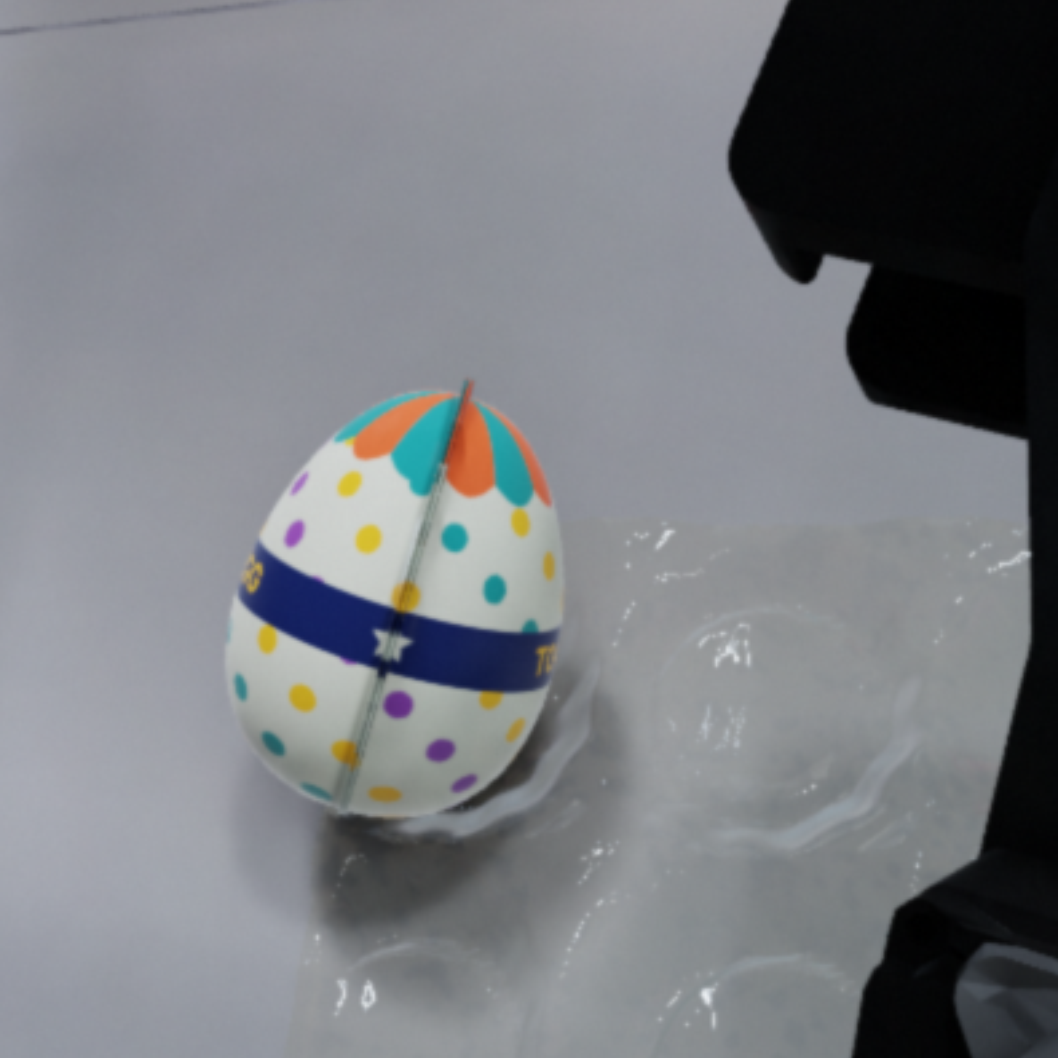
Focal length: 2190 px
> Does the toy egg at pixel <429, 534> stretch wider than 2.6 inches?
(A) Yes
(B) No
B
> Give me the range from the camera to the toy egg at pixel <429, 534>.
(A) 5.9 inches
(B) 2.8 inches
(C) 12.3 inches
C
